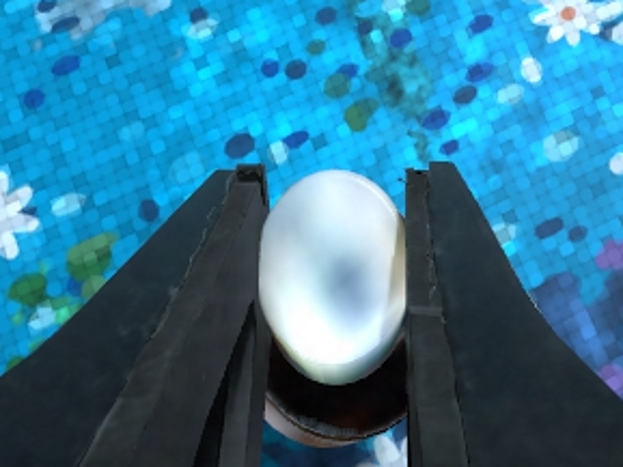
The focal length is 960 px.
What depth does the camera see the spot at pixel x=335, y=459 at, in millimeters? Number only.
175
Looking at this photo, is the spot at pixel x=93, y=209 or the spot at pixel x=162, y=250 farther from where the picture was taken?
spot at pixel x=93, y=209
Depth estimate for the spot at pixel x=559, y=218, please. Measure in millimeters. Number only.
179
